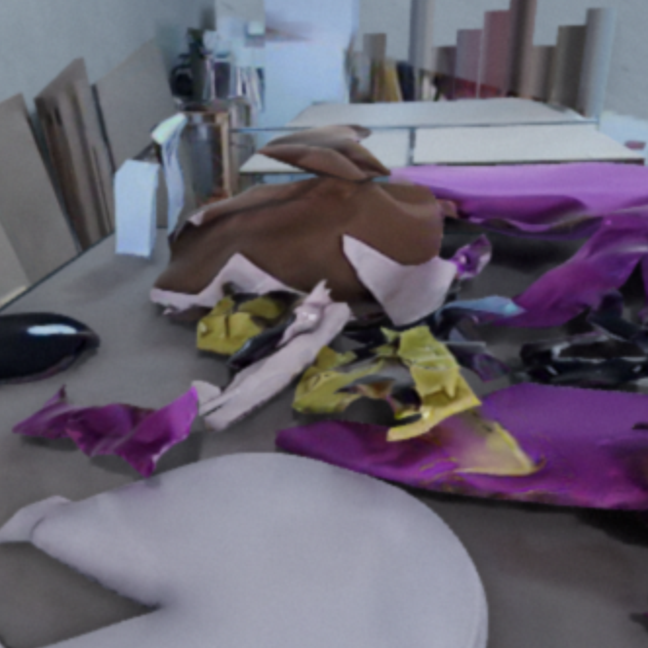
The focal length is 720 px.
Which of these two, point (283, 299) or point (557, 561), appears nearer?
point (557, 561)

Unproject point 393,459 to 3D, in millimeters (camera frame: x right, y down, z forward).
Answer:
(45, 92, 492)

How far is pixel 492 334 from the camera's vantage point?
74.8cm

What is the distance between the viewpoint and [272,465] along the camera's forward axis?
0.469 metres

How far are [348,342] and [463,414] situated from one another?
23.8 centimetres

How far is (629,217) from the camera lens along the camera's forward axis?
82.5cm

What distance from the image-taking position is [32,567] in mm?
413

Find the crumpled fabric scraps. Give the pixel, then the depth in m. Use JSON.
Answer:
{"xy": [299, 338], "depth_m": 0.618}

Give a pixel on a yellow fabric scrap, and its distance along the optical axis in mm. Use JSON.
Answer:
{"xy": [387, 367], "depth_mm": 521}

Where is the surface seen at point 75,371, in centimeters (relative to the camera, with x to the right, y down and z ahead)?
(-23.7, 4.6, 65.9)

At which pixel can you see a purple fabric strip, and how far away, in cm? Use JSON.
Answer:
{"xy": [104, 428], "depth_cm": 47.6}

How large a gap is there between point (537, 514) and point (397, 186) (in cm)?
43.7

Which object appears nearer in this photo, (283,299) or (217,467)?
(217,467)

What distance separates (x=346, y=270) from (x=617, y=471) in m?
0.368

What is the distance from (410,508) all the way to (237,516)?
0.104 m

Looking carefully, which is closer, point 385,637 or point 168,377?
point 385,637

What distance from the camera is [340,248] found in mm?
758

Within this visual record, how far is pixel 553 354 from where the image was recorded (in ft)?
2.003

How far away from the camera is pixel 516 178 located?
0.994m

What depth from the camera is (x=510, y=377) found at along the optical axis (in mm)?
658
